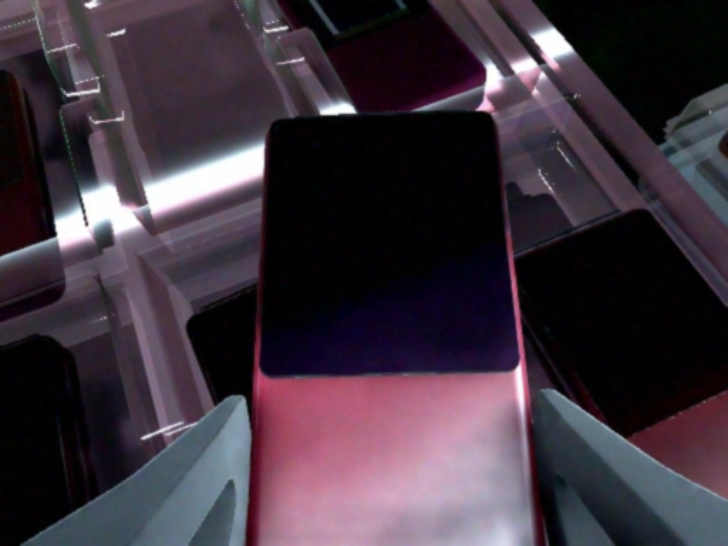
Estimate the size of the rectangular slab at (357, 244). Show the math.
True size: about 5.0 cm
Opposite edges: (264, 247), (507, 241)
Apparent size = sqrt((507 - 264)^2 + (247 - 241)^2) = 243 px
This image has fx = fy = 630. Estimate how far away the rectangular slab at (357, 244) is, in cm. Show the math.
Depth = focal length * true size / apparent size = 630 * 5.0 / 243 = 13.0 cm
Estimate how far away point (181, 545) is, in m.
0.08
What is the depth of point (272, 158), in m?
0.14
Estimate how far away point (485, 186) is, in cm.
13.2
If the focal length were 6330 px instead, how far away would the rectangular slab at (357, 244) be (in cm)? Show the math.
Depth = focal length * true size / apparent size = 6330 * 5.0 / 243 = 130.2 cm
